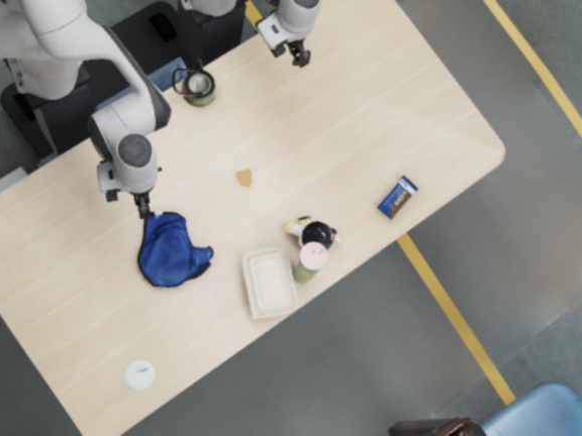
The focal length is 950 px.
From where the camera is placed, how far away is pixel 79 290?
8.051 ft

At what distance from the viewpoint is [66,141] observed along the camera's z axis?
2874mm

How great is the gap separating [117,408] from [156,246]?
41.8 cm

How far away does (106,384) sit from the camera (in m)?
2.41

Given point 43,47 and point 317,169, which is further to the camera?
point 317,169

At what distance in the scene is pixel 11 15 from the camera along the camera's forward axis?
85.55 inches

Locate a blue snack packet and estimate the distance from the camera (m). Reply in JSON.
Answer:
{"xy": [402, 191], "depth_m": 2.583}

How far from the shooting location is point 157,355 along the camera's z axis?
244.0 centimetres

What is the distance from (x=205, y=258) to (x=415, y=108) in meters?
0.74

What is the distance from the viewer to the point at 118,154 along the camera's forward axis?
1.96 metres

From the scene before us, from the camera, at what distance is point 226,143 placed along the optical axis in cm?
258.9

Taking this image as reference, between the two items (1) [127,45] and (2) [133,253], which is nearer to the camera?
(2) [133,253]

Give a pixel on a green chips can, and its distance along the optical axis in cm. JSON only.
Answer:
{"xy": [298, 269], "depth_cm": 241.1}

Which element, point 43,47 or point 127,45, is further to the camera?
point 127,45

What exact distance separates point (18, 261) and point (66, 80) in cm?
48.6

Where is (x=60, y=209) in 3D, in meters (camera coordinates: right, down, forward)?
(-0.600, -0.022, 2.495)

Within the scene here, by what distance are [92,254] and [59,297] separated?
0.447 feet

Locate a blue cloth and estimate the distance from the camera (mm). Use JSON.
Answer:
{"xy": [169, 246], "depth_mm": 2440}

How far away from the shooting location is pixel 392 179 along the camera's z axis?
2.62 metres

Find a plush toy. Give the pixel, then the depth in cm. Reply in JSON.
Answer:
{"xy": [312, 235], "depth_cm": 241.8}

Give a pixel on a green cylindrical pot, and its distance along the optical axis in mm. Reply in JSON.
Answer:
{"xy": [193, 89], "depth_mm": 2597}

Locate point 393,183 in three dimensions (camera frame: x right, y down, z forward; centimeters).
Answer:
(28.4, -9.6, 262.1)

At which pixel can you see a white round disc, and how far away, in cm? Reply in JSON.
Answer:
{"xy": [136, 373], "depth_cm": 242.3}
